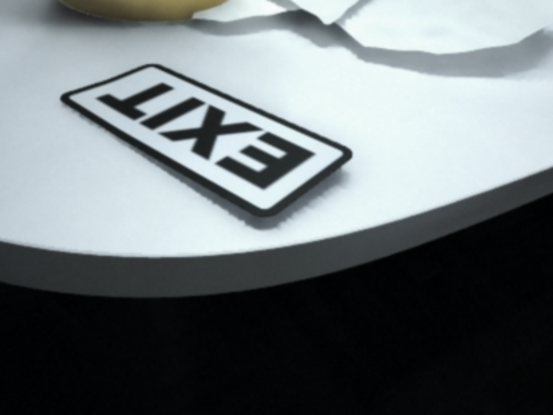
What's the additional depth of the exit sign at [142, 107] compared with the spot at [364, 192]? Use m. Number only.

0.027

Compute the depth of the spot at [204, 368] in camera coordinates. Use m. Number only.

0.913

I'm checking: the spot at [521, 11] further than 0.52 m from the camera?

no

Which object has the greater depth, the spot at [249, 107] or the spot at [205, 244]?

spot at [249, 107]

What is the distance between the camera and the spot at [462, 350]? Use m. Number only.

0.976

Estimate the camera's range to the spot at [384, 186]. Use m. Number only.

0.163

